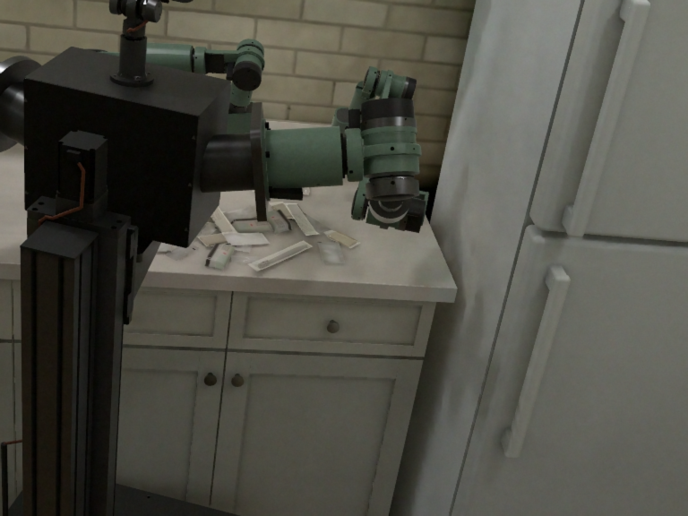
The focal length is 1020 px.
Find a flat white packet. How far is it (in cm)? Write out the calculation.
Pixel: (242, 236)
Endpoints: (225, 239), (266, 239)
Span in the image = 266 - 225 = 41 px
Physical span ≈ 9.1 cm
Distance = focal length × physical span / span in the image = 1020 × 9.1 / 41 = 226.4 cm
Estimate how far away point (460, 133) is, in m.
2.38
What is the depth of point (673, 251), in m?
1.88
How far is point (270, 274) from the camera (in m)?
2.13
